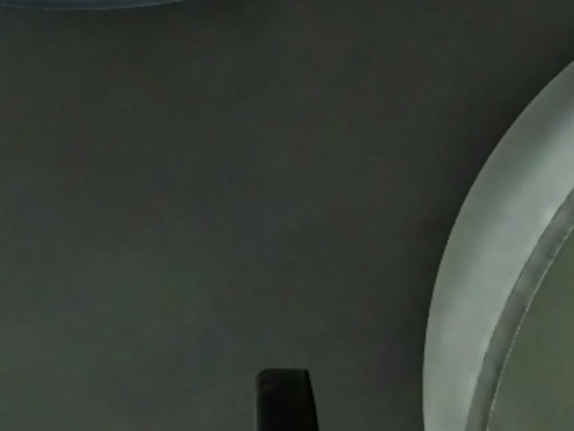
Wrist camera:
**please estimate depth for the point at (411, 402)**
251 millimetres

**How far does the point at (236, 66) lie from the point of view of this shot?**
225 millimetres

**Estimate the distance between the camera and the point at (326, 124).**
231 millimetres

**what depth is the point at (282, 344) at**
242 millimetres

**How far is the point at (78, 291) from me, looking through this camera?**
232 millimetres

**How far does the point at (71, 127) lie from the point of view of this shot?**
223 millimetres

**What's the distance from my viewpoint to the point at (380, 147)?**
234 millimetres

